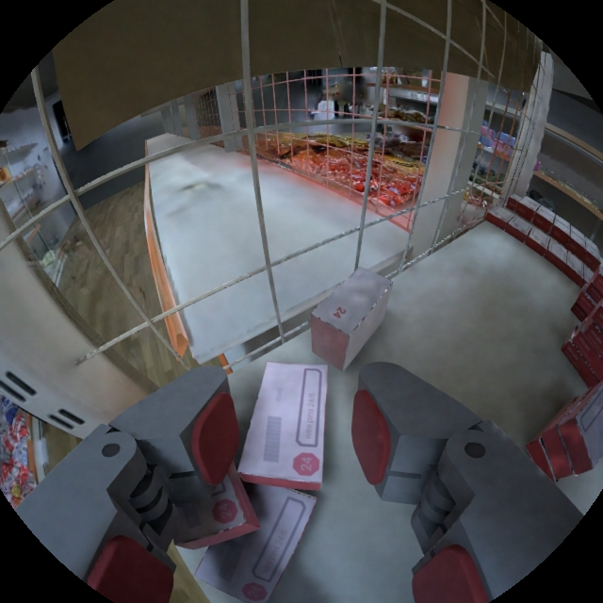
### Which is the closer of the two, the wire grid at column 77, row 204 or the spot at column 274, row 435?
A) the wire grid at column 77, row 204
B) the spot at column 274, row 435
A

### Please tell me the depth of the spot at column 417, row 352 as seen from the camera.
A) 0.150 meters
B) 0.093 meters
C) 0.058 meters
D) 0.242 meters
A

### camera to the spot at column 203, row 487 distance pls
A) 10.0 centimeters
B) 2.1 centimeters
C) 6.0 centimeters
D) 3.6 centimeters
C

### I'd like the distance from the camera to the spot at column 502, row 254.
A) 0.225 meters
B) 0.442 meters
A

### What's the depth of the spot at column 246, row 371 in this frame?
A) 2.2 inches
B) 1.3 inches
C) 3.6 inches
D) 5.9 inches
D

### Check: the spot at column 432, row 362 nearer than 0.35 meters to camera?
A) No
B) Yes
B

